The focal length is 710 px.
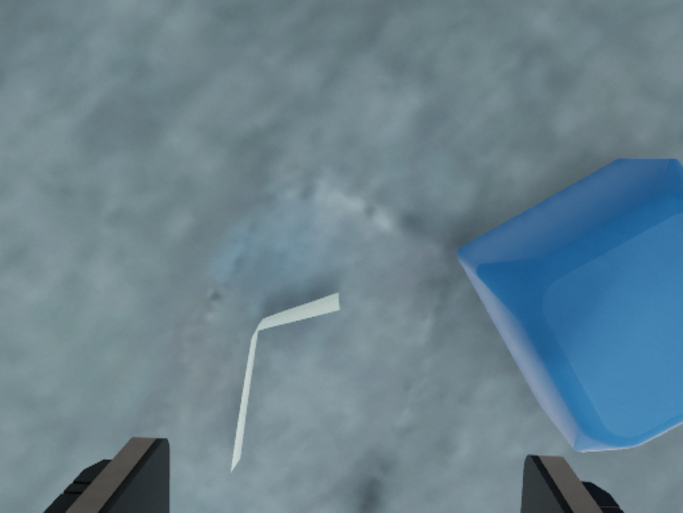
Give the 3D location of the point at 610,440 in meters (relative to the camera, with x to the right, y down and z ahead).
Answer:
(0.069, 0.047, 0.180)

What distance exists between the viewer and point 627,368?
0.578 ft

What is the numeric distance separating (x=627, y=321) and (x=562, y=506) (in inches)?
2.75

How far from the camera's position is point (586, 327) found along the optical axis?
175mm

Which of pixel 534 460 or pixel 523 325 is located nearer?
pixel 534 460

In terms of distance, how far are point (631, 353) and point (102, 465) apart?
0.413 feet

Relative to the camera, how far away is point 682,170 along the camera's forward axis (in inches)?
7.23

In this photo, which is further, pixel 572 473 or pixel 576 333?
pixel 576 333

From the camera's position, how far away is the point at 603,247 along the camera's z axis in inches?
6.81

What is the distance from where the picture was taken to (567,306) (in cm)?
17.4

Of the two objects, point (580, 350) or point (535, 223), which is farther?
point (535, 223)

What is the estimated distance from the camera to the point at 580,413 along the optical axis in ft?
0.592

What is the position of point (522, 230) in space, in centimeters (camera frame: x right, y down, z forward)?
(5.2, -0.8, 20.4)

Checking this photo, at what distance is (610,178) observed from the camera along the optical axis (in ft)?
0.674

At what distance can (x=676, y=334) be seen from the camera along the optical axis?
175mm
